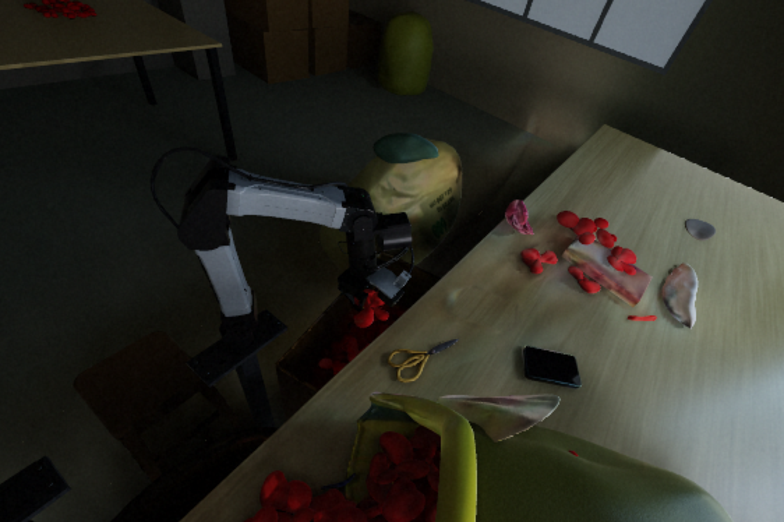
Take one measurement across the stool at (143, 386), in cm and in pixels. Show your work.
Physical size ≈ 37.2 cm
Edges: (116, 351), (186, 442)
Apparent size = √((186 - 116)² + (442 - 351)²) = 115 px
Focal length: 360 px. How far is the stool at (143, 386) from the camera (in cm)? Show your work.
Distance = focal length · physical size / apparent size = 360 · 37.2 / 115 = 116.5 cm
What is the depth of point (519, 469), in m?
0.536
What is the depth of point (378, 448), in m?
0.759
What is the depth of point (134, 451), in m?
1.037
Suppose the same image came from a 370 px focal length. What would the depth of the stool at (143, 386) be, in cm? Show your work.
Distance = focal length · physical size / apparent size = 370 · 37.2 / 115 = 119.7 cm
